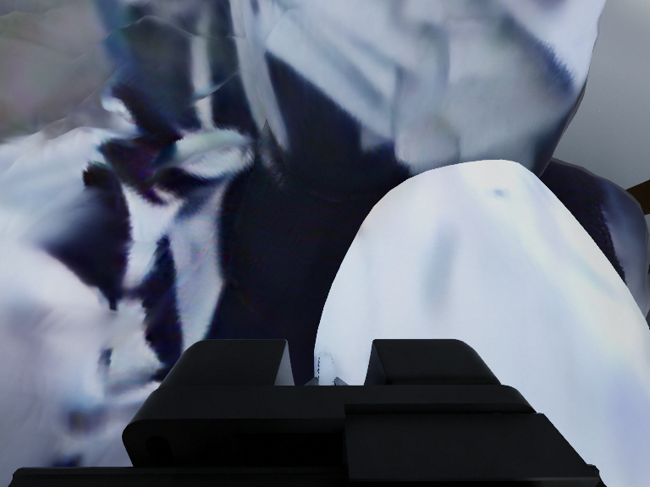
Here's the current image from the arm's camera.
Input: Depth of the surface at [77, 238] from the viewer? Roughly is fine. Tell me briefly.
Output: 21 centimeters or so.
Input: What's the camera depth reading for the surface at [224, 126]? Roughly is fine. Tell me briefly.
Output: About 26 centimeters from the camera.
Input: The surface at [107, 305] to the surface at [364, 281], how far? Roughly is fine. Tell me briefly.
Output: About 23 centimeters.
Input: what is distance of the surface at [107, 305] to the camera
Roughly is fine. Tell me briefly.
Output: Its depth is about 21 centimeters.
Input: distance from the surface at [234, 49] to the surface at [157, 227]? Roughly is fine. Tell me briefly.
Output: Just about 23 centimeters.
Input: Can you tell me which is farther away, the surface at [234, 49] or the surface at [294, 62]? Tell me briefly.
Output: the surface at [234, 49]
